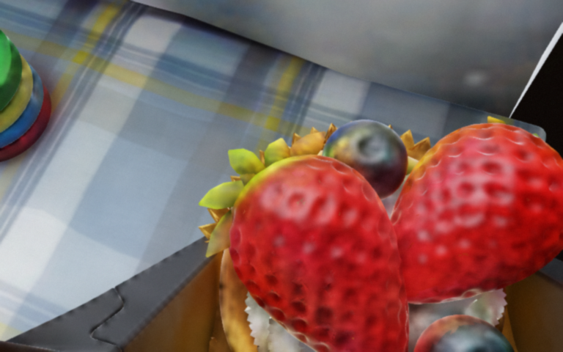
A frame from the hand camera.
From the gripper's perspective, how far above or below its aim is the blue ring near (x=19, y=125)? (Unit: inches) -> Up by 0.4 inches
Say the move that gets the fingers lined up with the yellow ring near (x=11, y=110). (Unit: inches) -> Left by 4.7 inches; up by 0.6 inches
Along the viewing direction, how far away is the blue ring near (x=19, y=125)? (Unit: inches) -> Approx. 7.3 inches
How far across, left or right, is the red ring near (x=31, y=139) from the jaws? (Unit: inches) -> Left by 4.7 inches
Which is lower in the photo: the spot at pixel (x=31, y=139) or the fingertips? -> The fingertips
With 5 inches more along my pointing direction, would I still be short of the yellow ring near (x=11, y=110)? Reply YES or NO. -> NO
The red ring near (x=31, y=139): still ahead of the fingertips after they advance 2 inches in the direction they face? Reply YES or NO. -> YES
